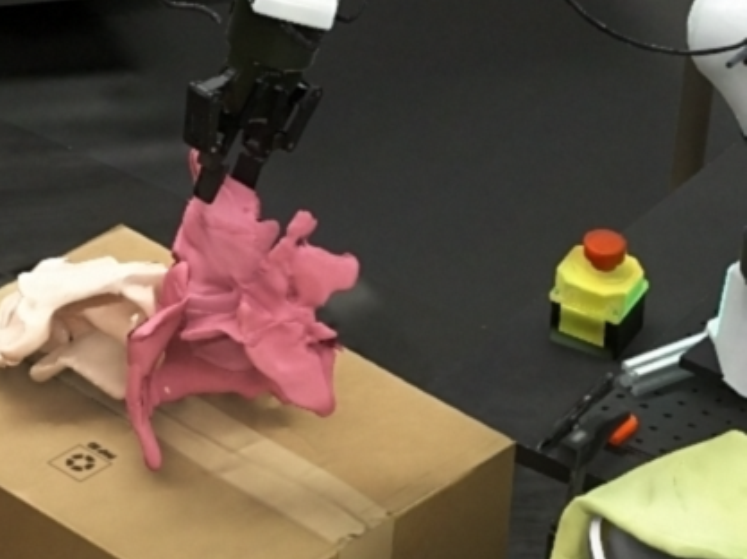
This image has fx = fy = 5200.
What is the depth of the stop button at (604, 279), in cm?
477.4
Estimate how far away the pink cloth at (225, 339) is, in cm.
417.6
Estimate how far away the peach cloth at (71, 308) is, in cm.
434.8
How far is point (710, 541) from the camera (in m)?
4.07
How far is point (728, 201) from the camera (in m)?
5.03
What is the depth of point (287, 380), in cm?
416.7
